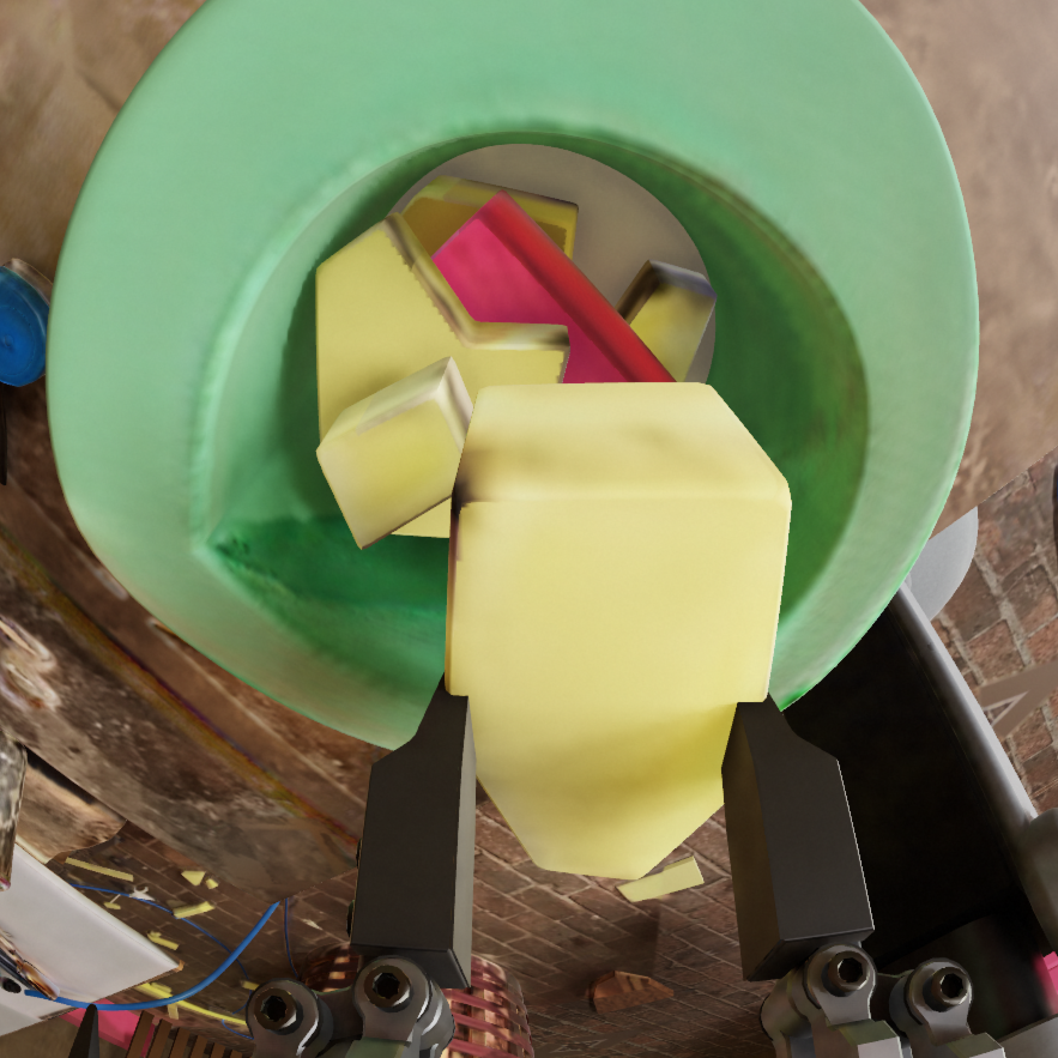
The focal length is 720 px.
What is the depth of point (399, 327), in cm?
18.0
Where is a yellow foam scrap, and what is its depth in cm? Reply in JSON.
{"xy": [630, 538], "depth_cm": 8.9}
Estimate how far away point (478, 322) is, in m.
0.20
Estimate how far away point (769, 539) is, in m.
0.09
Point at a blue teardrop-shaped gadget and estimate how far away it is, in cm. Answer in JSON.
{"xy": [2, 296], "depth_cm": 26.2}
